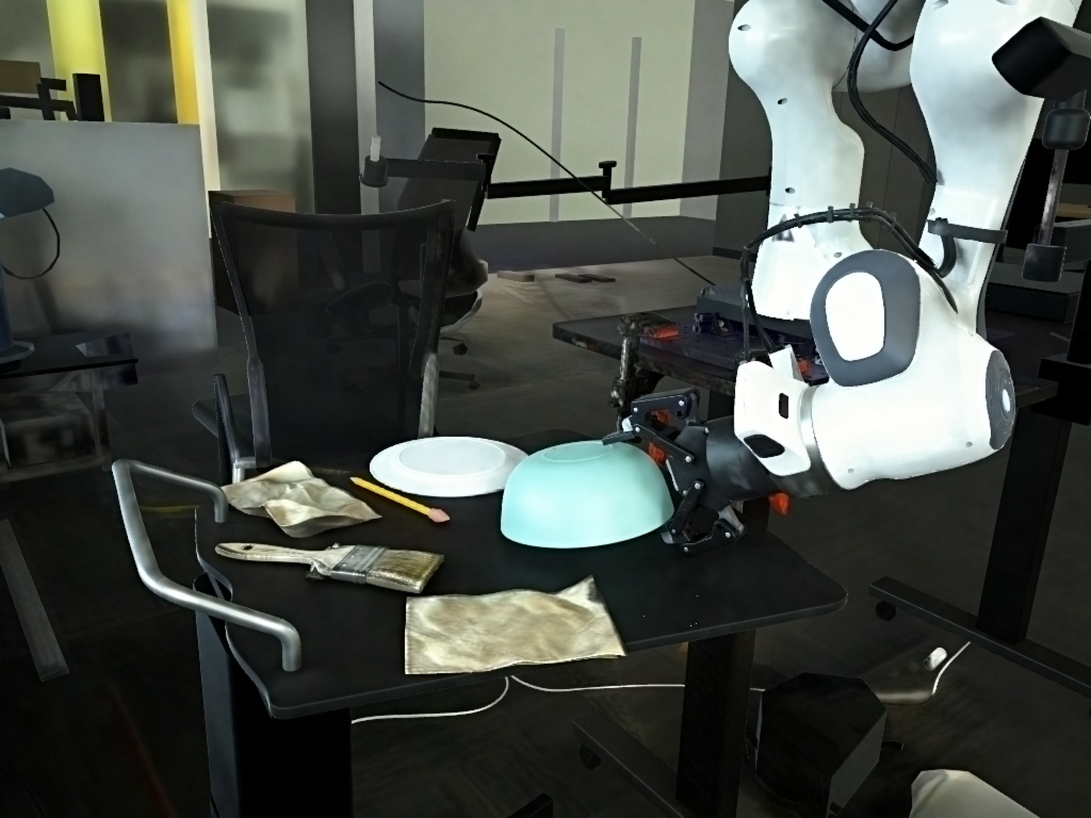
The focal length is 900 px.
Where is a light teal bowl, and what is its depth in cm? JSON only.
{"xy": [563, 504], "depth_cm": 82.0}
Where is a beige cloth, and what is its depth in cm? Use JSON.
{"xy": [552, 619], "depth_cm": 73.6}
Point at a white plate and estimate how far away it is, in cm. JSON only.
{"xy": [437, 473], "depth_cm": 101.3}
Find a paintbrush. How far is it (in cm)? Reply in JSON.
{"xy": [375, 566], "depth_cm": 79.5}
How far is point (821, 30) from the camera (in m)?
1.043
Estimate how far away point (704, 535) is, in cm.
84.1
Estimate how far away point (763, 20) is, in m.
1.039
